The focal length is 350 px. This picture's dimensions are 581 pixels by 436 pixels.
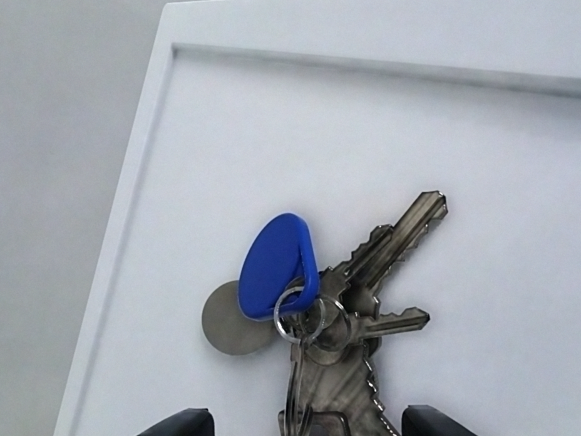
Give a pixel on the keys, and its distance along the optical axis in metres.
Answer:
[323,393], 0.083 metres

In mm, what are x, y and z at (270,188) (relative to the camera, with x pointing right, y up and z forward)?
(-6, 9, 116)

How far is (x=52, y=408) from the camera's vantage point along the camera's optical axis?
0.471 meters

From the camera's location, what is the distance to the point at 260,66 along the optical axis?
0.419 ft

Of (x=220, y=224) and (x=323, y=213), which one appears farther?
(x=220, y=224)

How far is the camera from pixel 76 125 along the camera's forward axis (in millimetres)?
290

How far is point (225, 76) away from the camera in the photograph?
0.469 feet

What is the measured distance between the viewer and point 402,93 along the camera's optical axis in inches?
3.37

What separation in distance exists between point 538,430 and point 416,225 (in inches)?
1.76

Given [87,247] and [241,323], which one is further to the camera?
[87,247]

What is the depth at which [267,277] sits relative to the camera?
95mm

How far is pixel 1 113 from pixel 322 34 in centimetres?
26.0

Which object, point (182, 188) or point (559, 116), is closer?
point (559, 116)

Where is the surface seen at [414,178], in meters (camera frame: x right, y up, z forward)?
(0.030, 0.009, 0.081)

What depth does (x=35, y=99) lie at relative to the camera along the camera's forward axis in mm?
267

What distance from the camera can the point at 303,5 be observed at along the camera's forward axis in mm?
111

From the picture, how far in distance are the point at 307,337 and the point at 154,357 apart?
108mm

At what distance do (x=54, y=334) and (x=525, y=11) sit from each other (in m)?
0.480
